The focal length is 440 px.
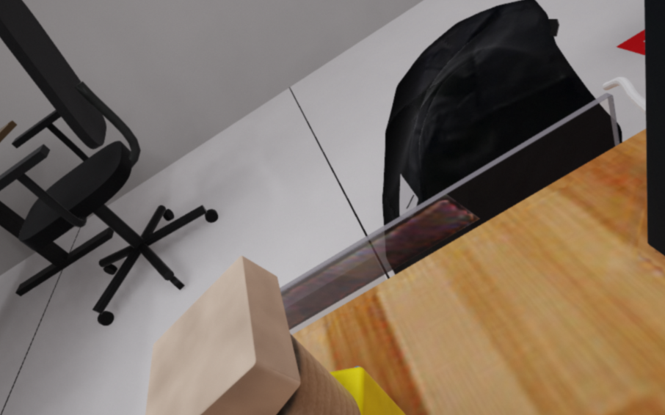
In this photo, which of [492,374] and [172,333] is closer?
[172,333]

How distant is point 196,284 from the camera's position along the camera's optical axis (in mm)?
1682

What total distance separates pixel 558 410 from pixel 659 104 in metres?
0.095

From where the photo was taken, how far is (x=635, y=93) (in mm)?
153

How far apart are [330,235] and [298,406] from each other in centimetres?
140.6

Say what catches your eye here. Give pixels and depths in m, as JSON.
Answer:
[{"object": "beige block", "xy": [247, 344], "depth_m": 0.074}]

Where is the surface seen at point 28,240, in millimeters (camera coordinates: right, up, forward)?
(-1047, -113, 1497)

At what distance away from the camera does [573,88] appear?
2.569 ft

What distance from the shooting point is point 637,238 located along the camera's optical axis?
16.6 cm

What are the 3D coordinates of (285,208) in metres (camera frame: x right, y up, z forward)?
(-0.189, -0.005, 1.750)

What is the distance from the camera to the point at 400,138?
1.171m

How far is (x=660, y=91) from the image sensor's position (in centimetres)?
11.4

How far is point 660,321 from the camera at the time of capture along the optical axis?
14.4 cm

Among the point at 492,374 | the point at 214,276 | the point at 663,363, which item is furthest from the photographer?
the point at 214,276

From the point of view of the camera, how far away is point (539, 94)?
2.547 ft

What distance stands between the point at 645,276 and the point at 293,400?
0.449 ft

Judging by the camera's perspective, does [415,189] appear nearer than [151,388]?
No

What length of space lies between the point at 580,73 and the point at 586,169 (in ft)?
4.877
